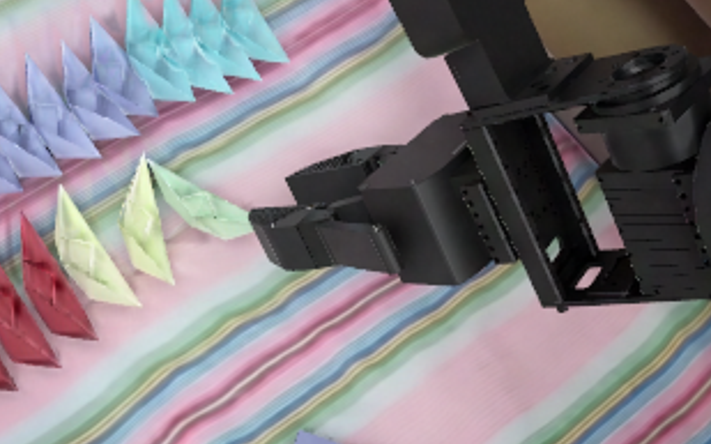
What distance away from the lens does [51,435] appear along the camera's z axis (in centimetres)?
53.7

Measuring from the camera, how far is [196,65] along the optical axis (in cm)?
64.4

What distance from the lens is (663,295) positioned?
0.400 meters

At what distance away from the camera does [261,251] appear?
0.609 meters

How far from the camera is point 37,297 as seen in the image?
54.8 cm

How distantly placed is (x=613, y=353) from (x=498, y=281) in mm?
86

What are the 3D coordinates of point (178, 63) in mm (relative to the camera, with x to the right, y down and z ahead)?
(-117, -103, 631)

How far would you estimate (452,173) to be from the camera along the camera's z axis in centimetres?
43.2

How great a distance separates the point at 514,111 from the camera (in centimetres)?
38.9

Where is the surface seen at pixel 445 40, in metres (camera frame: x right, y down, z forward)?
(0.034, -0.070, 0.385)

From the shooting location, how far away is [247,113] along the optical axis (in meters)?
0.645

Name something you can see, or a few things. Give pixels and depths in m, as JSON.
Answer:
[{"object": "pale green paper boat", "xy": [146, 219], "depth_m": 0.580}, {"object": "turquoise paper boat", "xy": [256, 33], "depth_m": 0.660}, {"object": "periwinkle paper boat", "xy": [24, 162], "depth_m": 0.579}]

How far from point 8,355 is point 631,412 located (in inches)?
15.22
